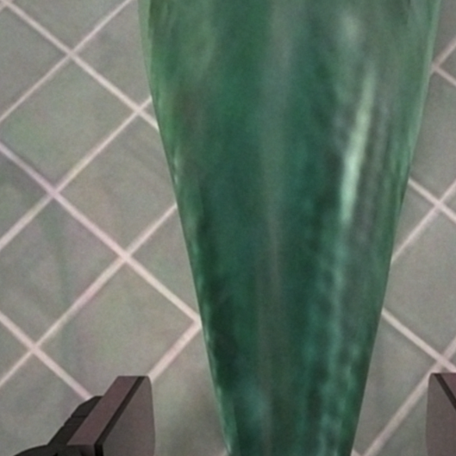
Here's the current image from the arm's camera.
To line up with point (155, 277), the gripper must shift left.
Depth aside, aligning with point (141, 227) needs a move of 0.057 m left and 0.032 m up.
The fingertips would draw even with point (155, 277) after a forward move of 0.088 m.
The camera sees point (141, 227) at a depth of 0.235 m.
In my own camera frame, to point at point (155, 277) I have to go up.
